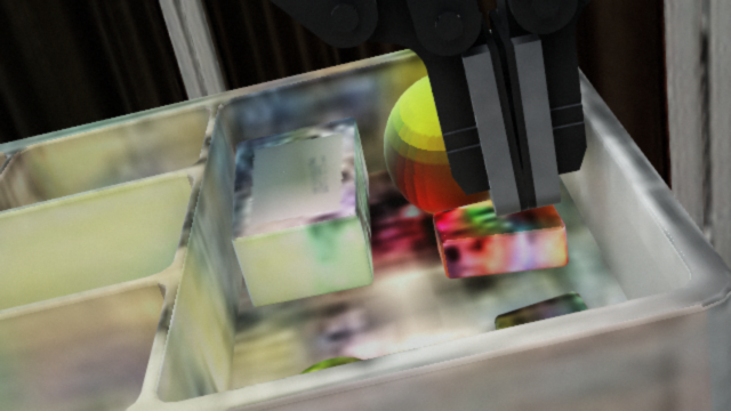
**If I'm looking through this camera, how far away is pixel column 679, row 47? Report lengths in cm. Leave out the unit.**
80.5

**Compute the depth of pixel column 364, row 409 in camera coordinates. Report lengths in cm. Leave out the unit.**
14.1

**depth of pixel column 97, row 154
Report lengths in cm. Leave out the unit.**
25.0

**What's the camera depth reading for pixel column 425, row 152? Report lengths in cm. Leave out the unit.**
21.5

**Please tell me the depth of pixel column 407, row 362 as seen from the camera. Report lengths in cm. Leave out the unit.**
14.0

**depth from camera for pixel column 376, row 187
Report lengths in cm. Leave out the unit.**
25.5

